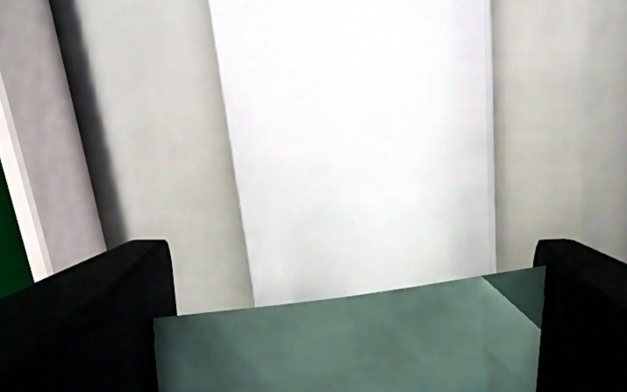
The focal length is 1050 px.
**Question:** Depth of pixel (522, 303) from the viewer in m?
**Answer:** 0.074 meters

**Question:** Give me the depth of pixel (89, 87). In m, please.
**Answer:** 0.119 meters

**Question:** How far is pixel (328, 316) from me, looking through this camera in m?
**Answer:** 0.072 meters

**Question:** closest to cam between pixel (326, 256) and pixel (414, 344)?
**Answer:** pixel (414, 344)

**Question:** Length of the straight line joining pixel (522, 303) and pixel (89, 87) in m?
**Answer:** 0.064 meters

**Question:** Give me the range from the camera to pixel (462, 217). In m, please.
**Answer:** 0.123 meters

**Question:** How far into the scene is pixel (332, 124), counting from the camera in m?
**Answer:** 0.118 meters

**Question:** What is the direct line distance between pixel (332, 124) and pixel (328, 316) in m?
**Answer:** 0.049 meters

